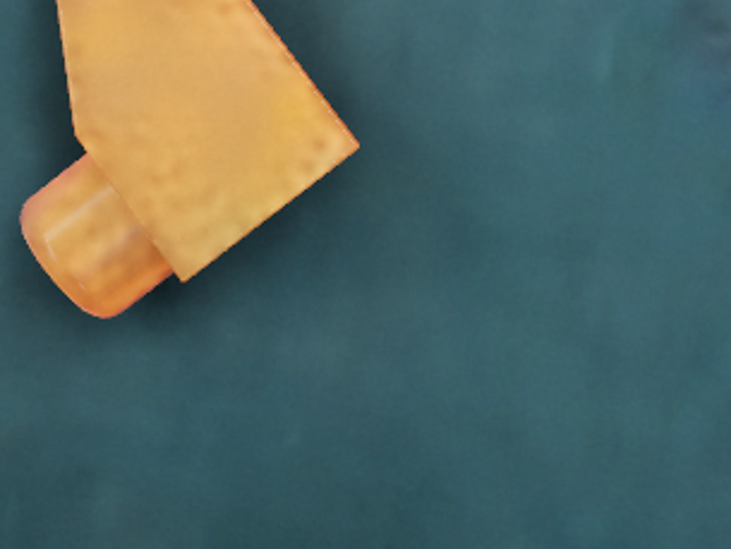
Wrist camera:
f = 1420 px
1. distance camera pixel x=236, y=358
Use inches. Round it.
Roughly 11 inches.
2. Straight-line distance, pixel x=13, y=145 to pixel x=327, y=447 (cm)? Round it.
I'd say 8 centimetres.
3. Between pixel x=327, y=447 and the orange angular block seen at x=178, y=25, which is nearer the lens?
The orange angular block seen at x=178, y=25, I think.
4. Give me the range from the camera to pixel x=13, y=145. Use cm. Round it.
Maybe 27 centimetres.
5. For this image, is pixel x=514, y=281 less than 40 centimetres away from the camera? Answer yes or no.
yes
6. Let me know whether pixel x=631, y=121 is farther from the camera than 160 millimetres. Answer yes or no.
yes
